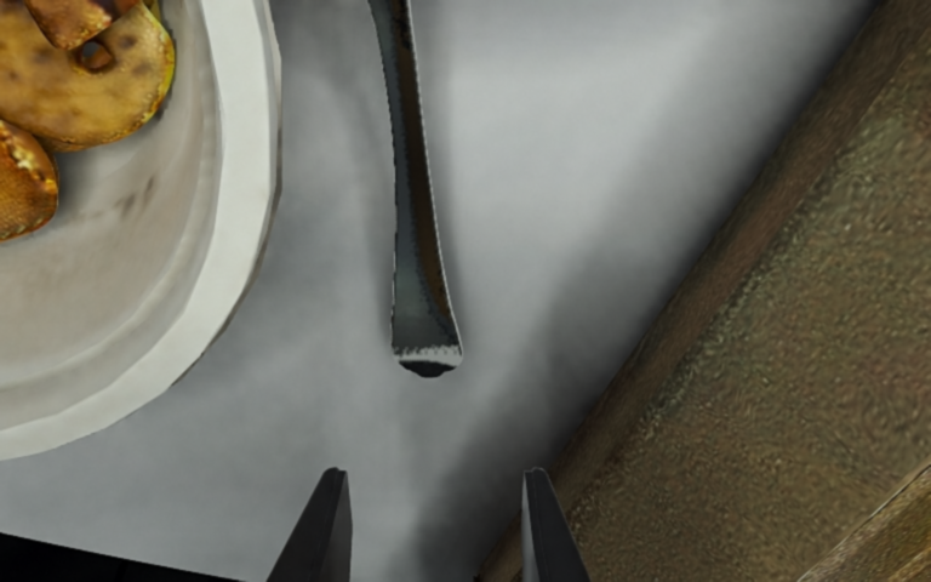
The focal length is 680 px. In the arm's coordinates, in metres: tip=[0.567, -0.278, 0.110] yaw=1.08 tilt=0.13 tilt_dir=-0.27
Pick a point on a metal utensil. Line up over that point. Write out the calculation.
Metal utensil: pixel (427, 331)
Going straight down, the gripper lands at: (438, 256)
Error right in the image ≈ -0.004 m
Error up in the image ≈ -0.029 m
Image right, in the arm's axes = (cos(yaw), sin(yaw)) = (cos(1.08), sin(1.08)) = (0.471, 0.882)
Image up, in the arm's axes = (-sin(yaw), cos(yaw)) = (-0.882, 0.471)
Move = error right * image right + error up * image up = -0.004 * (0.471, 0.882) + (-0.029) * (-0.882, 0.471) = (0.024, -0.017) m
Target = tip + move = (0.567, -0.278) + (0.024, -0.017) = (0.591, -0.295) m
Length of the move = sqrt(0.024^2 + (-0.017)^2) = 0.029 m
Lined up to begin with (within 0.02 m)? 0.029 >= 0.02, so no
